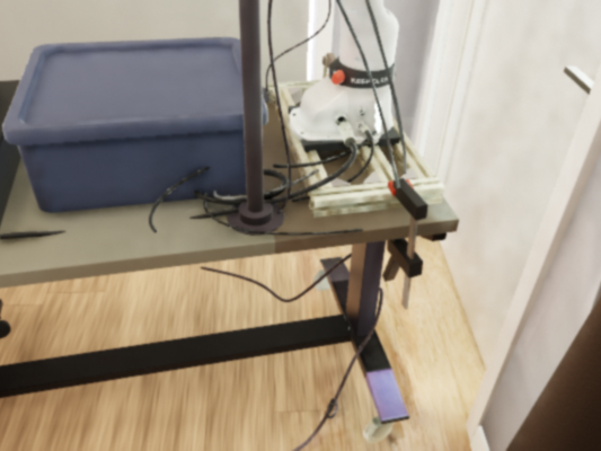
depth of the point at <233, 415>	152 cm
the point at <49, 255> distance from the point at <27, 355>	90 cm
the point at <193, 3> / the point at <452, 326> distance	131 cm
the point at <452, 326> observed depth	179 cm
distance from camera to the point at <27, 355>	166 cm
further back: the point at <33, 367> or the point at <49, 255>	The point at <33, 367>
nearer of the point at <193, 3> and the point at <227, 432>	The point at <227, 432>
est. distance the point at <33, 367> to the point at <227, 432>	53 cm
